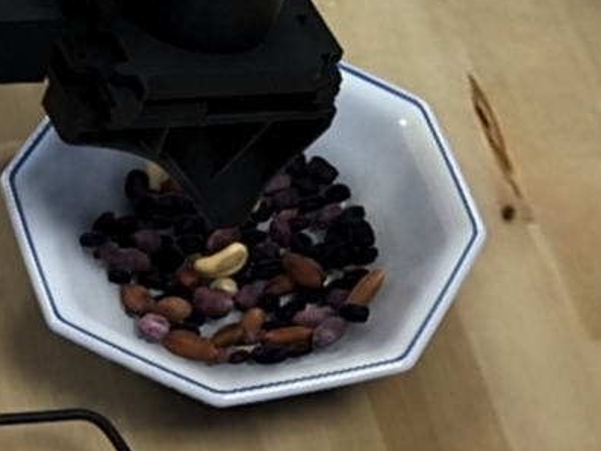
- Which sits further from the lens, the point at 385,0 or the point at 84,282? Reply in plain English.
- The point at 385,0, by depth.
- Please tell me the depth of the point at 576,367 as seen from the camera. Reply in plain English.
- The depth is 94.4 centimeters.
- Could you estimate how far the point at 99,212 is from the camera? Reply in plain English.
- The camera is 94.4 centimeters from the point at 99,212.
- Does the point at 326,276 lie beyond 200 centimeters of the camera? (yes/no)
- No.
